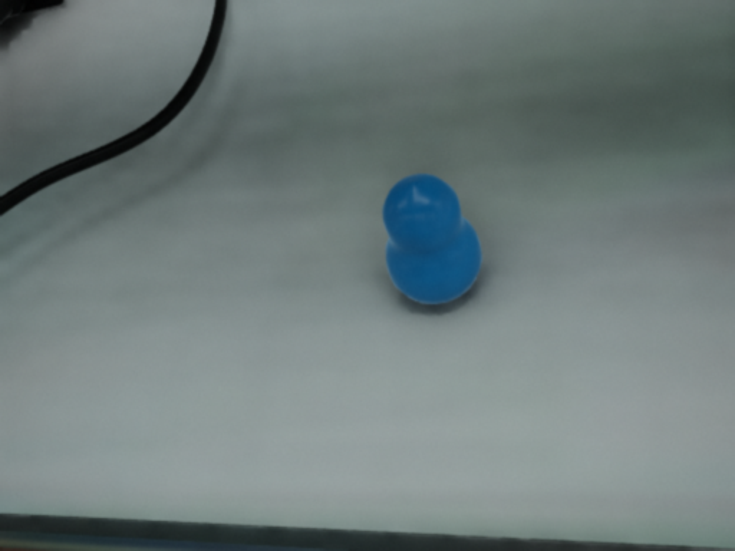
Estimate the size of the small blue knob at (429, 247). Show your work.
Actual size: about 3.3 cm
Endpoints: (396, 182), (455, 298)
Apparent size = sqrt((455 - 396)^2 + (298 - 182)^2) = 130 px
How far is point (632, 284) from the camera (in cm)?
19.6
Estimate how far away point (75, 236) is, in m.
0.26
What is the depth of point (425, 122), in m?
0.26
